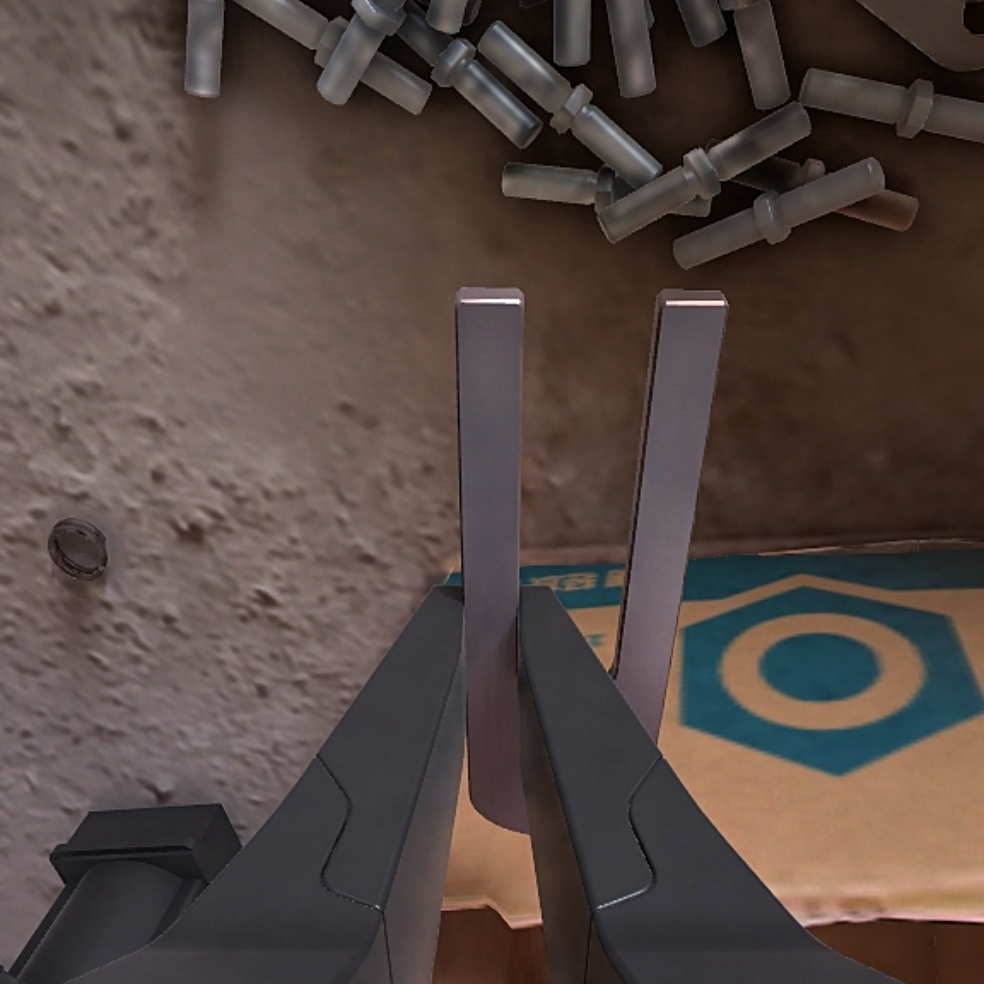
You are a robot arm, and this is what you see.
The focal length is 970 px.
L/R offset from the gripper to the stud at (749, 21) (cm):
right by 5.6
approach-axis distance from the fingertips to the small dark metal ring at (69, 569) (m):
0.161
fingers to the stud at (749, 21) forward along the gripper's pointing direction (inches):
5.5
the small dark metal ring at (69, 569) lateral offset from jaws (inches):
left by 5.7
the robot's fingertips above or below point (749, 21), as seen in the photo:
below
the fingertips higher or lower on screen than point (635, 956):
higher
